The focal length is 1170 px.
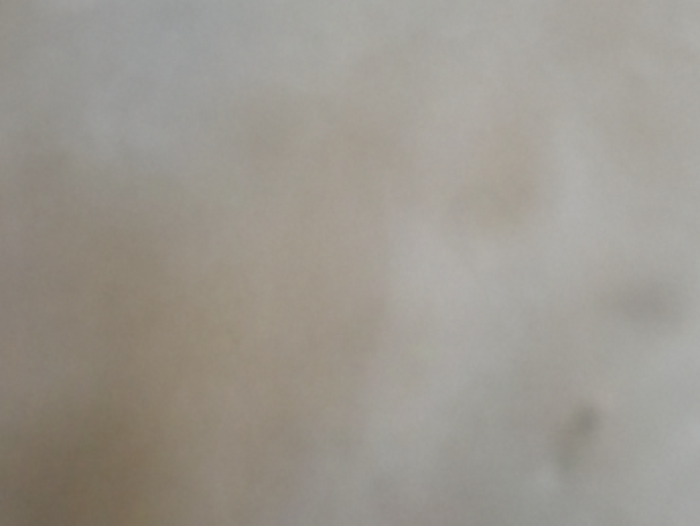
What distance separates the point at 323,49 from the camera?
0.361 feet

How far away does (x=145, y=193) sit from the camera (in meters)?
0.109

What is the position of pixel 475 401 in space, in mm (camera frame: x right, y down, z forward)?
(11, 12, 105)

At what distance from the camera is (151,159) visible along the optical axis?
10.9 cm

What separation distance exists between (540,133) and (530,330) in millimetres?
18

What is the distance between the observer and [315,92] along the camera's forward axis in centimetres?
11.0

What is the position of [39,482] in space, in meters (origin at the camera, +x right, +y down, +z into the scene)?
(-0.028, 0.019, 0.105)

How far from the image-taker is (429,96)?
4.30 inches

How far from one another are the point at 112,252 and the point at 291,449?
0.024 metres

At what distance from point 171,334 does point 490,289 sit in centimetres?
2.9

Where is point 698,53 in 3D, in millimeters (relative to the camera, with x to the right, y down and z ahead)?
(33, -20, 109)

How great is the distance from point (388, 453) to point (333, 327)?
12mm

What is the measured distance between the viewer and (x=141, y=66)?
0.111 metres

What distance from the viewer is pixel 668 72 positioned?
10.9cm

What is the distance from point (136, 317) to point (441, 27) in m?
0.039

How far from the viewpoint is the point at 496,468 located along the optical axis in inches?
4.10

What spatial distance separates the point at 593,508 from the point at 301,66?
0.159ft

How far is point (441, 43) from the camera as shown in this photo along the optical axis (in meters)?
0.110
